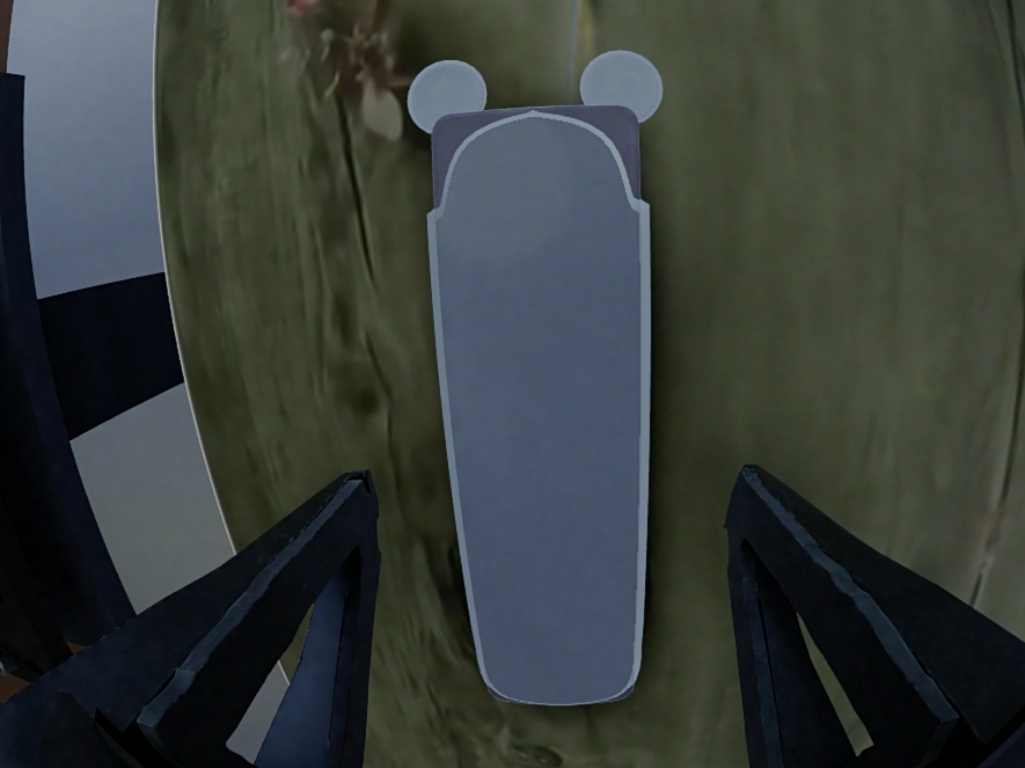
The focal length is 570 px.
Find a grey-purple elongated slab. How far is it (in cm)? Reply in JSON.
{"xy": [543, 234], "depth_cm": 10.9}
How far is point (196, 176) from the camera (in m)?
0.116
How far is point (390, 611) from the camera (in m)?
0.158
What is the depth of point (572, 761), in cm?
18.1
